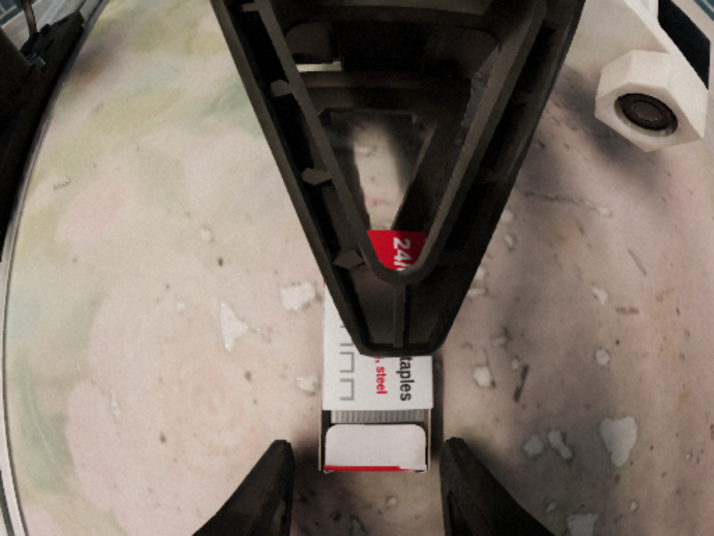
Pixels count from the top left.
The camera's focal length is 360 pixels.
the spot at pixel x=534, y=256 observed depth: 0.117 m.
the spot at pixel x=101, y=14 compared to the spot at pixel x=446, y=360, nearer: The spot at pixel x=446, y=360.
the spot at pixel x=416, y=388 camera distance: 0.090 m.
the spot at pixel x=689, y=187 depth value: 0.128 m.
